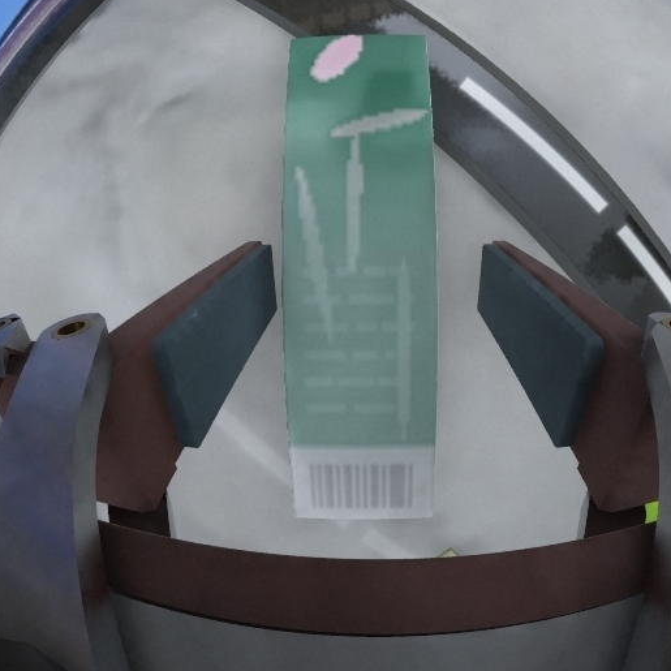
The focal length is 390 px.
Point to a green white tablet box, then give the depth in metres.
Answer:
[366,261], 0.090 metres

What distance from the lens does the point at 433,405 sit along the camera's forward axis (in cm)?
9.2

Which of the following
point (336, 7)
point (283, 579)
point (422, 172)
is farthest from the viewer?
point (336, 7)

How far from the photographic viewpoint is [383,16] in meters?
0.132

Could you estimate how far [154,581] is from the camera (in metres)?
0.019

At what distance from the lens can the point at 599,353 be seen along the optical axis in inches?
1.79

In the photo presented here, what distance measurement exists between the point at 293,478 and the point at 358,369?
3.4 centimetres

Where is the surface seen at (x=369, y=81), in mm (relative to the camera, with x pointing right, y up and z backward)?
(7, 64, -85)

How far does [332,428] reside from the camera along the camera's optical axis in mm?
95

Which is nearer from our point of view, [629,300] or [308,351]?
[308,351]

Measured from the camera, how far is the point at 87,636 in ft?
0.037

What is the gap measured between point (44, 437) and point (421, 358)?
0.262ft

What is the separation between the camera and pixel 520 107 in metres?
0.131

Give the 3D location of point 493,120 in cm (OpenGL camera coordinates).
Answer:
(6.3, 8.7, -13.3)

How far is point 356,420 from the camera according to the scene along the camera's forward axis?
0.094 meters

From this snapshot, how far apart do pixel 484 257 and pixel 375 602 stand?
94mm

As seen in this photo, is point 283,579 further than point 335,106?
No
